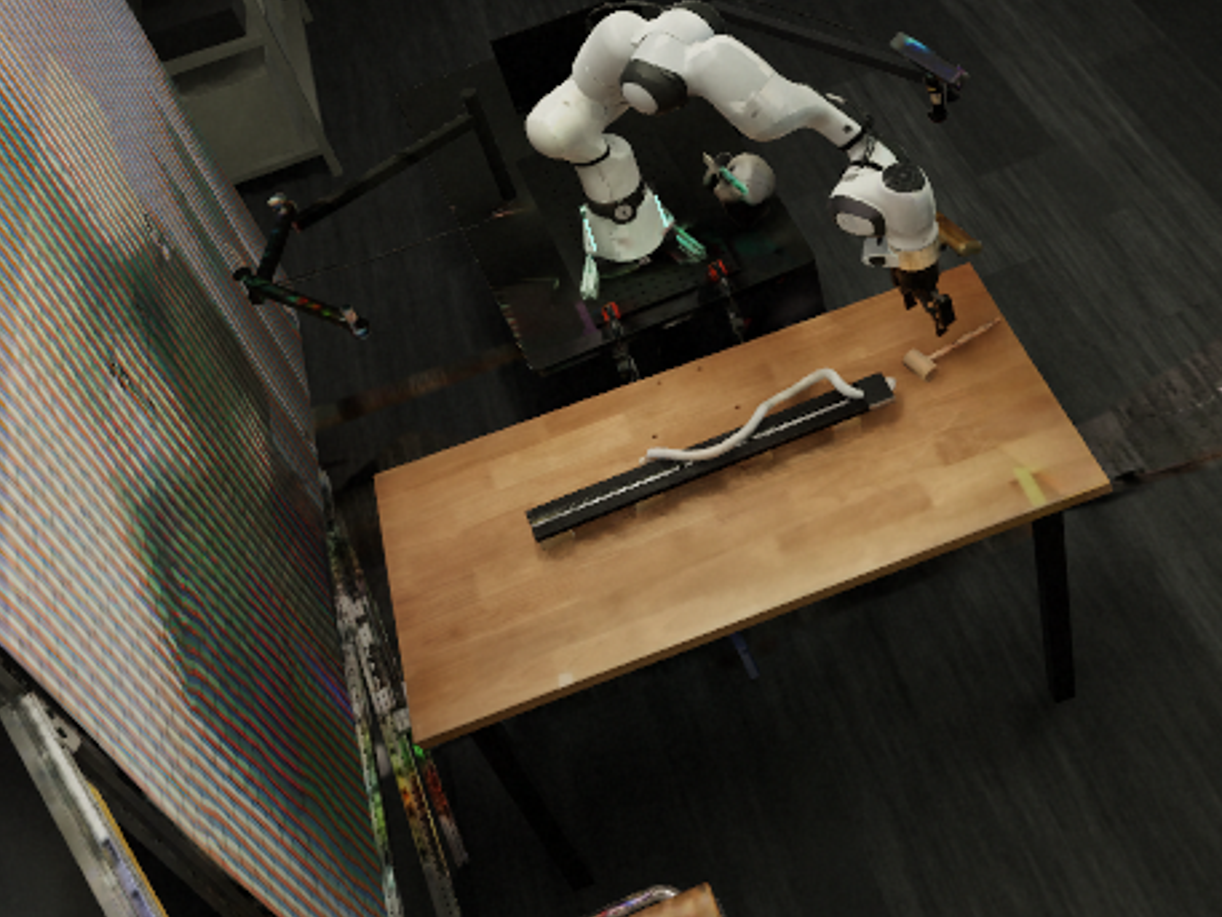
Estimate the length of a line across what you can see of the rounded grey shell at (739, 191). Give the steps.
Real size ≈ 14.6 cm
Endpoints: (739, 155), (739, 227)
Size in pixels = 227 − 155 = 72 px
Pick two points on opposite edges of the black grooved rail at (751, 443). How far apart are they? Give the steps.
Real size ≈ 67.7 cm
Endpoints: (532, 531), (895, 386)
Size in pixels = √((895 − 532)² + (531 − 386)²) = 391 px
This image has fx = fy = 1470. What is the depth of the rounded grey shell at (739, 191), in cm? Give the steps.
Depth = focal length × real size / size in pixels = 1470 × 14.6 / 72 = 298.1 cm
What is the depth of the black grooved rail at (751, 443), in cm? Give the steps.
Depth = focal length × real size / size in pixels = 1470 × 67.7 / 391 = 254.5 cm
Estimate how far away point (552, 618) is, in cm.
245.1
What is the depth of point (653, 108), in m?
2.390
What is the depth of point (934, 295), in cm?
253.5
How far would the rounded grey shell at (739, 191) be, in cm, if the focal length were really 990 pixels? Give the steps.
Depth = focal length × real size / size in pixels = 990 × 14.6 / 72 = 200.8 cm
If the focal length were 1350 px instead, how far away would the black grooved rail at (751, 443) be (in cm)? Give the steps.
Depth = focal length × real size / size in pixels = 1350 × 67.7 / 391 = 233.7 cm
